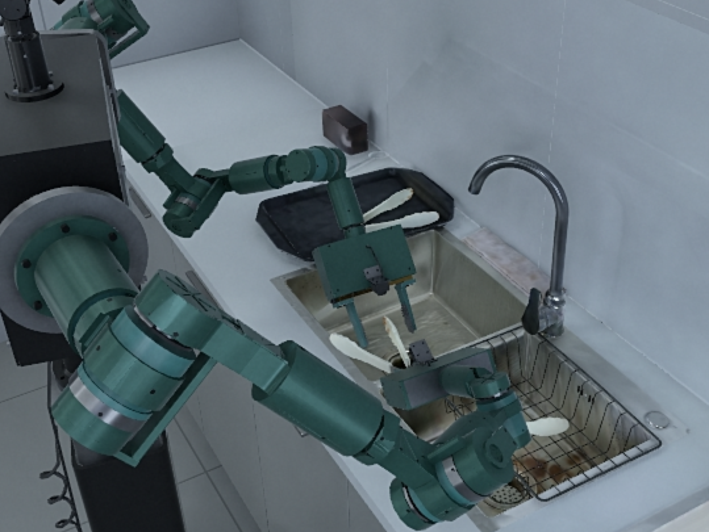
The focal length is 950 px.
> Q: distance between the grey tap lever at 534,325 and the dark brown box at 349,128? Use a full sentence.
The segment joining the grey tap lever at 534,325 and the dark brown box at 349,128 has a length of 0.84 m.
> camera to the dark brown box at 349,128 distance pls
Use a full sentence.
The camera is separated from the dark brown box at 349,128 by 2.36 m.
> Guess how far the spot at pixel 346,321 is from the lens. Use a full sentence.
The spot at pixel 346,321 sits 2.11 m from the camera.
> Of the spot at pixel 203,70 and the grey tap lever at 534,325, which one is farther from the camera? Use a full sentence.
In terms of distance to the camera, between the grey tap lever at 534,325 and the spot at pixel 203,70 the larger belongs to the spot at pixel 203,70.
